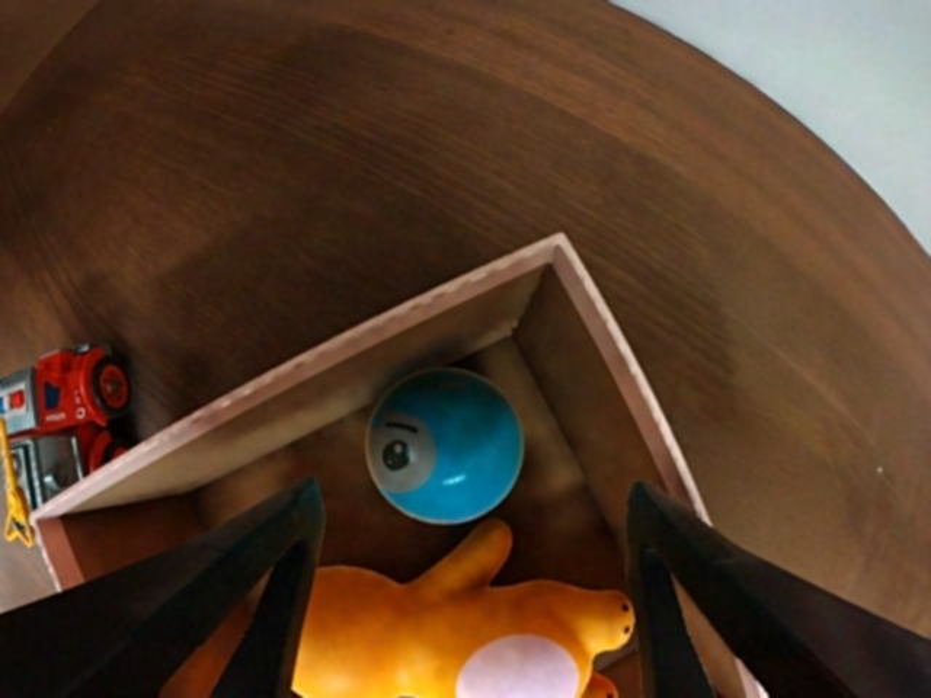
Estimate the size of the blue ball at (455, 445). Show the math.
True size ≈ 5.5 cm
Edges: (365, 445), (523, 445)
Size in pixels = 523 − 365 = 158 px
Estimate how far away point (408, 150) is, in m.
0.21
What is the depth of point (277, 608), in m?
0.07
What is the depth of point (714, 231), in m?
0.21
